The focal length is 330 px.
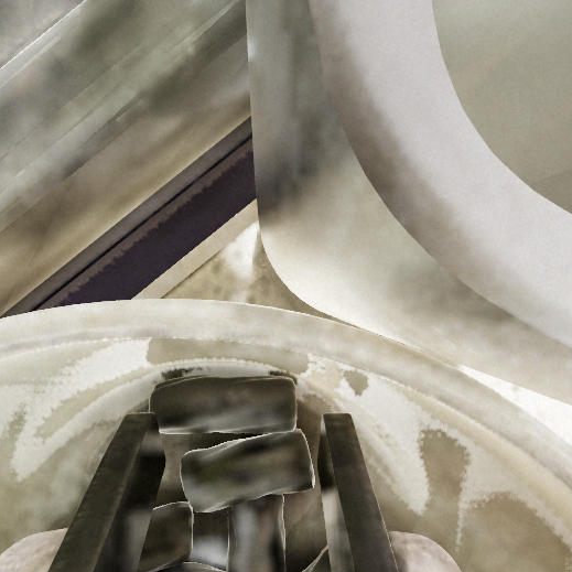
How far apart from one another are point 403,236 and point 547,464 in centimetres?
4.1

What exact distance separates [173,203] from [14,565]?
9.9cm

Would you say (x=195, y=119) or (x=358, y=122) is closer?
(x=358, y=122)

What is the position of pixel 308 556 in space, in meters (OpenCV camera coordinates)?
(0.007, 0.094, 0.111)

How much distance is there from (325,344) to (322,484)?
6.3cm

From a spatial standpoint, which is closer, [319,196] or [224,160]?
[319,196]

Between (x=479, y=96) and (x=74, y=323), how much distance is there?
107 millimetres

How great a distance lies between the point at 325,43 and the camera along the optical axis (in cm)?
2.3

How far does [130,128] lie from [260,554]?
120 mm

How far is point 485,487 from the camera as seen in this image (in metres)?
0.07

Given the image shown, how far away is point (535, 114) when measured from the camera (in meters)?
0.08

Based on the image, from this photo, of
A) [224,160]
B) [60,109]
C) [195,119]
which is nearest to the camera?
[60,109]

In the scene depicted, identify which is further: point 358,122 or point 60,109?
point 60,109

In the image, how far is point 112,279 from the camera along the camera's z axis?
13.5 centimetres

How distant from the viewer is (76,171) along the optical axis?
6.2 centimetres

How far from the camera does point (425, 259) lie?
0.057 ft

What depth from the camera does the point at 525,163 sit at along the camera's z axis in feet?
0.29

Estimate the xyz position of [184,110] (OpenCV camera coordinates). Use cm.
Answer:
(-2.2, -3.7, 7.1)

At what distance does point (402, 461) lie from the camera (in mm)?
90

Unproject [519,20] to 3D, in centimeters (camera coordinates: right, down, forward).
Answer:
(4.7, -5.3, 7.3)

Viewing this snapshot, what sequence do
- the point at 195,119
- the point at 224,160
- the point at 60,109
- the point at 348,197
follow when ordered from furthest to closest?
the point at 224,160 > the point at 195,119 > the point at 60,109 > the point at 348,197

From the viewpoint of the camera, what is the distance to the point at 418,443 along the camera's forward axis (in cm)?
7.4

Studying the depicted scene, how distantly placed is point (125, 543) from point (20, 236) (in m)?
0.07
